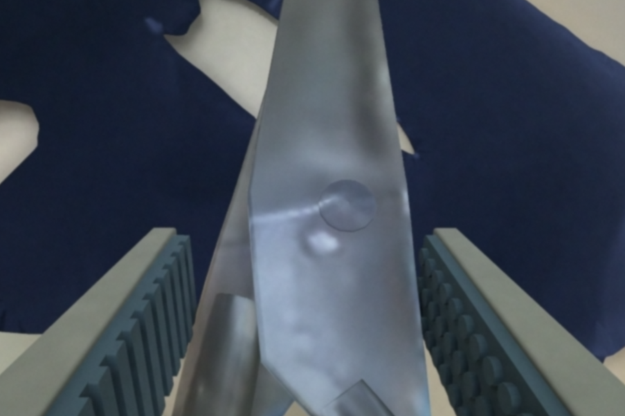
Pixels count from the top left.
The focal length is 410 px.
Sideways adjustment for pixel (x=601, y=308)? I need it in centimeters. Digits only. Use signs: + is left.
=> -15.9
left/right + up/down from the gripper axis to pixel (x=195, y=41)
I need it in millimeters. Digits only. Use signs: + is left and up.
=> (57, 47)
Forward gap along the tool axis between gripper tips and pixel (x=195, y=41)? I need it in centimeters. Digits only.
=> 16.0
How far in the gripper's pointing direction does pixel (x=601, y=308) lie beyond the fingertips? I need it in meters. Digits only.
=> 0.113
